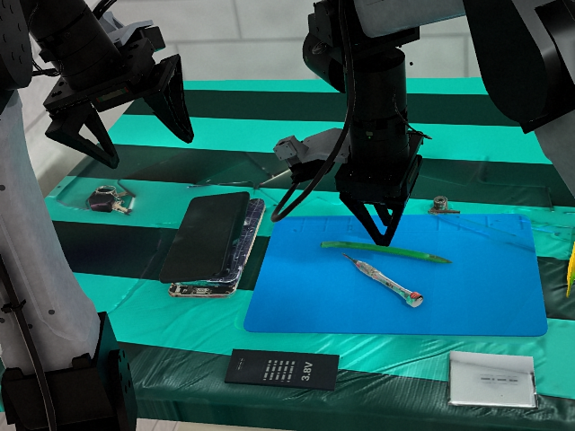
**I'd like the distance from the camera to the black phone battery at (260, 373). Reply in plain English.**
The range from the camera to the black phone battery at (260, 373) is 72.3 centimetres.

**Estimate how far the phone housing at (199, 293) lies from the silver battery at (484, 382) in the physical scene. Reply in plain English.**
Between the silver battery at (484, 382) and the phone housing at (199, 293), the distance is 31.3 centimetres.

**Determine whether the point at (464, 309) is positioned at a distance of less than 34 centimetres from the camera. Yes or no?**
No.

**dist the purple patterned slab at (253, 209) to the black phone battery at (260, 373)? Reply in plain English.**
The segment joining the purple patterned slab at (253, 209) and the black phone battery at (260, 373) has a length of 25.7 centimetres.

